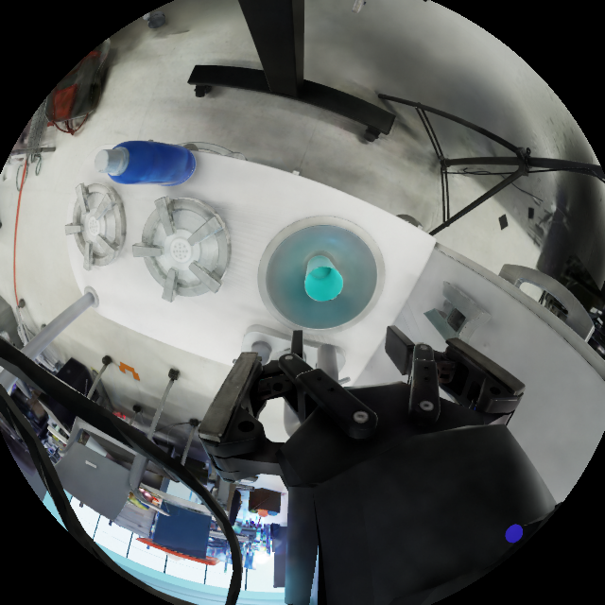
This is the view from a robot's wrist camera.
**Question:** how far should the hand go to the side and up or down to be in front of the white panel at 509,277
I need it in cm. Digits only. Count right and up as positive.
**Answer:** [18.0, 5.2]

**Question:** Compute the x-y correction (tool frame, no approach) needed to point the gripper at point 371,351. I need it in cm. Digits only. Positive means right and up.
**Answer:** [7.7, -9.7]

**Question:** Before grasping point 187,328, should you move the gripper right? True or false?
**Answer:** False

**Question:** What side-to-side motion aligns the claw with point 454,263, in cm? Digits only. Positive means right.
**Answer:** 14.4

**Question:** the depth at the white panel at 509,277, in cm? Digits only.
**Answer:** 16.1

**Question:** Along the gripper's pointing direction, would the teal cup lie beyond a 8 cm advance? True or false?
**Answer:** True

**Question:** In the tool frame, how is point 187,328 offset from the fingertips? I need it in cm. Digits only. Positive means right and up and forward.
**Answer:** [-21.0, -5.6, 14.0]

